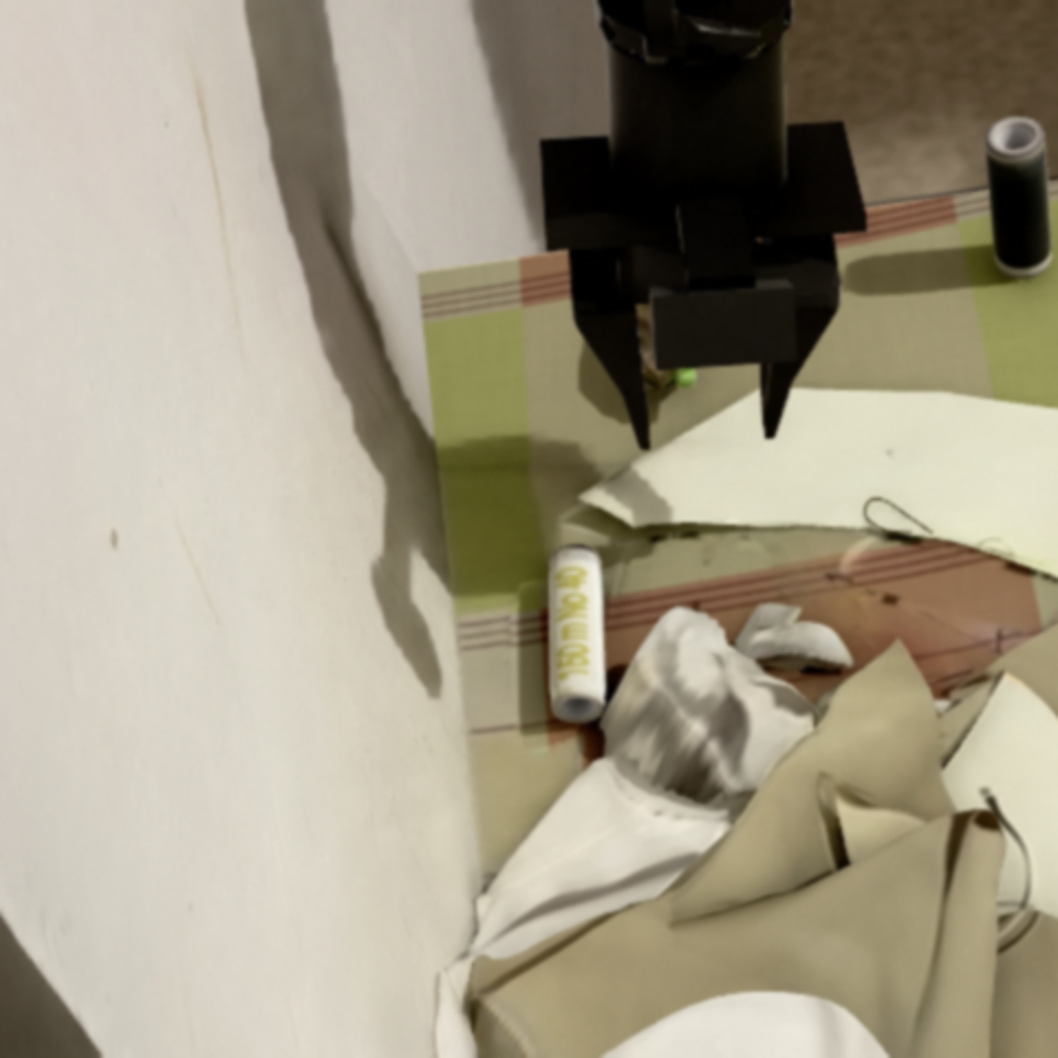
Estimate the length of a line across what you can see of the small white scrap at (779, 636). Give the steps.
Real span ≈ 3.7 cm
Endpoints: (741, 631), (843, 645)
Span in pixels = √((843 - 741)² + (645 - 631)²) = 103 px
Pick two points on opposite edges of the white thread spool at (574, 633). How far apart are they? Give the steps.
Real span ≈ 1.9 cm
Endpoints: (549, 634), (603, 632)
Span in pixels = √((603 - 549)² + (634 - 632)²) = 54 px
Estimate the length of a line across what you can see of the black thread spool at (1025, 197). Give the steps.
Real span ≈ 2.2 cm
Endpoints: (990, 200), (1048, 196)
Span in pixels = √((1048 - 990)² + (200 - 196)²) = 58 px
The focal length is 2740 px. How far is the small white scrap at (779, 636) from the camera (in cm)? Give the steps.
Depth = focal length · real span / span in pixels = 2740 · 3.7 / 103 = 98.4 cm
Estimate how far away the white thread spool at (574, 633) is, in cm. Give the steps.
Depth = focal length · real span / span in pixels = 2740 · 1.9 / 54 = 96.4 cm
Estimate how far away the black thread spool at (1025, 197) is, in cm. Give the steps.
Depth = focal length · real span / span in pixels = 2740 · 2.2 / 58 = 103.9 cm
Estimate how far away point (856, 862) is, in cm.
85.6
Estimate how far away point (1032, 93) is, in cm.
218.4
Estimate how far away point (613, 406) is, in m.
1.045
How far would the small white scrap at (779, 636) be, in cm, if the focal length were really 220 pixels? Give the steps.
Depth = focal length · real span / span in pixels = 220 · 3.7 / 103 = 7.9 cm
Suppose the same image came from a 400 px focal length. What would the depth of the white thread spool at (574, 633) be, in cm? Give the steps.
Depth = focal length · real span / span in pixels = 400 · 1.9 / 54 = 14.1 cm
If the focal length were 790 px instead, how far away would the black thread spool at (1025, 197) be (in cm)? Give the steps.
Depth = focal length · real span / span in pixels = 790 · 2.2 / 58 = 30.0 cm
